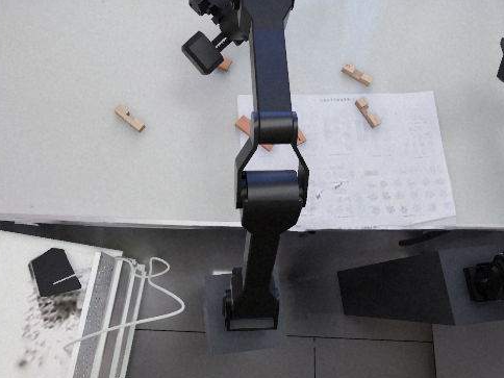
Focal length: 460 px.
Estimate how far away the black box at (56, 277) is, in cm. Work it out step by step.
Physical span ≈ 10.6 cm
Edges: (49, 249), (61, 293)
Apparent span = √((61 − 49)² + (293 − 249)²) = 46 px
Depth = focal length × physical span ÷ apparent span = 460 × 10.6 ÷ 46 = 106.0 cm
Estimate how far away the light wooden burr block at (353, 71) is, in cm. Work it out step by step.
Physical span ≈ 6.7 cm
Edges: (343, 66), (371, 82)
Apparent span = √((371 − 343)² + (82 − 66)²) = 32 px
Depth = focal length × physical span ÷ apparent span = 460 × 6.7 ÷ 32 = 96.3 cm
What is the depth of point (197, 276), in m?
1.536
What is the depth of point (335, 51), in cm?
101.5
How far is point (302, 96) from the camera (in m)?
0.977
